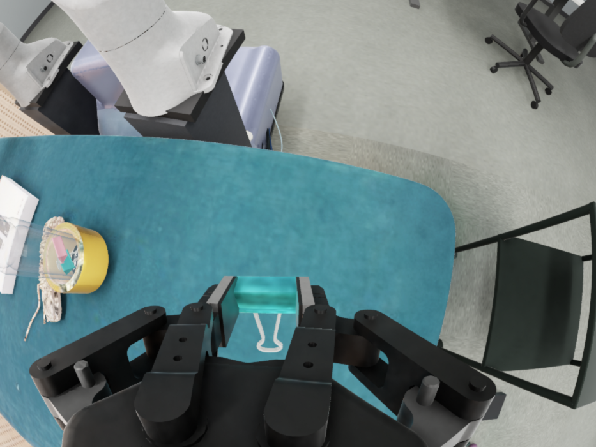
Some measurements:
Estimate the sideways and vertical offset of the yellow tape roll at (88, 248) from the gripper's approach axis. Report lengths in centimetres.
Left by 25.9 cm, down by 1.7 cm.
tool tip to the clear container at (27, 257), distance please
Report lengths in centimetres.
28.5 cm.
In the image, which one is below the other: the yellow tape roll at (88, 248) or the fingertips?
The fingertips.
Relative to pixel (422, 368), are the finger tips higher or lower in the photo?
Higher.
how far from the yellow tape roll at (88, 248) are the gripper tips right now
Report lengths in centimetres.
30.5 cm.
